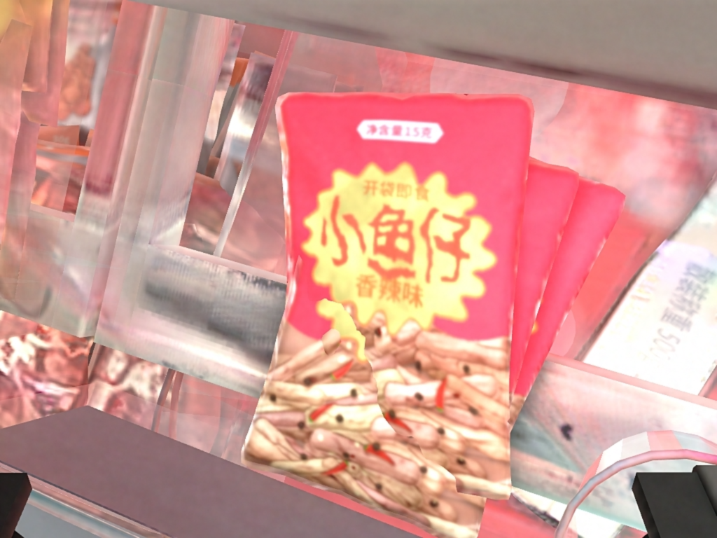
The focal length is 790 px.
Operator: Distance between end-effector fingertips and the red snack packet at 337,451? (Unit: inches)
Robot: 5.2
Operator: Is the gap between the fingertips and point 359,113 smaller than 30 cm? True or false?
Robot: true
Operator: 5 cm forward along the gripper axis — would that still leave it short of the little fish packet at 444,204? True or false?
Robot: true
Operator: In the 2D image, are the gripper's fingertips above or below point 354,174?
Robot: below
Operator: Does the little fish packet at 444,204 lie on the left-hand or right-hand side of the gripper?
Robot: right
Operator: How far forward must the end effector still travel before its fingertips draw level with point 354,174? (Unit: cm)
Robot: 13.0
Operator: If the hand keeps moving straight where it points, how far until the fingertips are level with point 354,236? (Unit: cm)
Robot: 12.0
